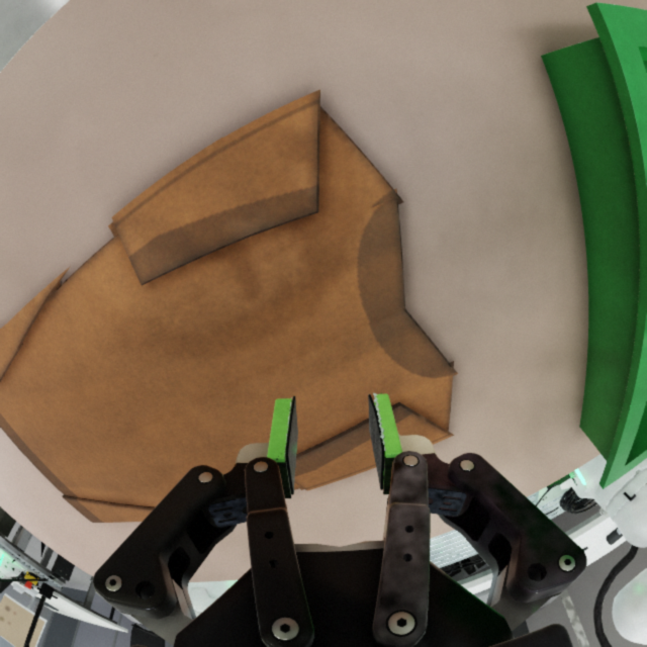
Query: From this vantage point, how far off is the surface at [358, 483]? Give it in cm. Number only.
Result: 27.6
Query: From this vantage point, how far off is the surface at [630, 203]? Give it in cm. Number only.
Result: 12.5
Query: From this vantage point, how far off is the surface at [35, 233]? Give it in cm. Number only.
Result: 16.5
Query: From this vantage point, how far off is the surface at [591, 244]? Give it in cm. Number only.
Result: 17.7
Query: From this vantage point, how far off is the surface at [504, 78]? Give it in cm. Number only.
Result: 13.9
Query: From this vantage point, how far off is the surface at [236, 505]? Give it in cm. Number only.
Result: 9.8
